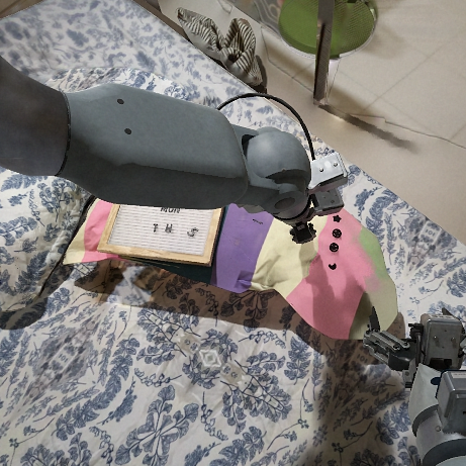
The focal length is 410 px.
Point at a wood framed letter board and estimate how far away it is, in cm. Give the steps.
Pixel: (132, 237)
Edges: (106, 222), (217, 237)
Apparent size = sqrt((217 - 106)^2 + (237 - 222)^2) = 112 px
Real size ≈ 23.1 cm
Distance = focal length * real size / apparent size = 410 * 23.1 / 112 = 84.6 cm
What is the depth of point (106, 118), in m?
0.343
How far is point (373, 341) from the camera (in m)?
0.554
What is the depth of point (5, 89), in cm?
27.6
